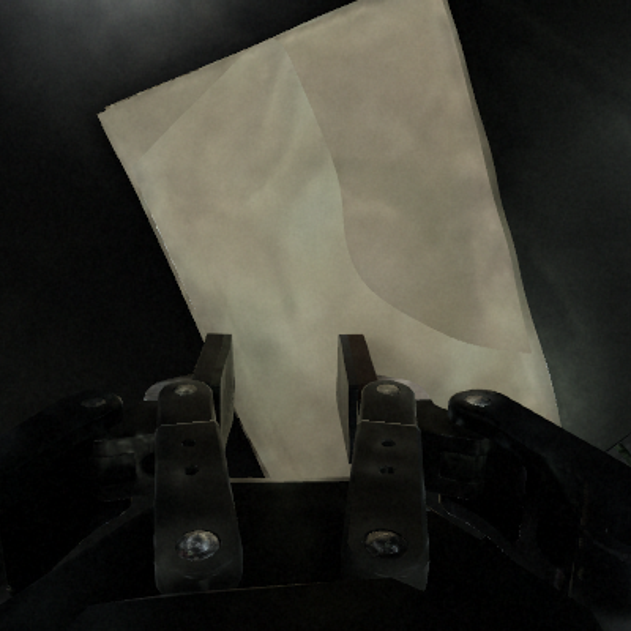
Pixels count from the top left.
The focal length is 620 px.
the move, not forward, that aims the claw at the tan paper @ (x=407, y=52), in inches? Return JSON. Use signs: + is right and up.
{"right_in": 1.4, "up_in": 3.5}
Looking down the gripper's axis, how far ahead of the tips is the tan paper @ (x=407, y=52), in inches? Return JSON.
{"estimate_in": 1.1}
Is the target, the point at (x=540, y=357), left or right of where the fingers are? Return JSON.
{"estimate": "right"}
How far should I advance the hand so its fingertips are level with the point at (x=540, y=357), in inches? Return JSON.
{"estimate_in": 1.1}
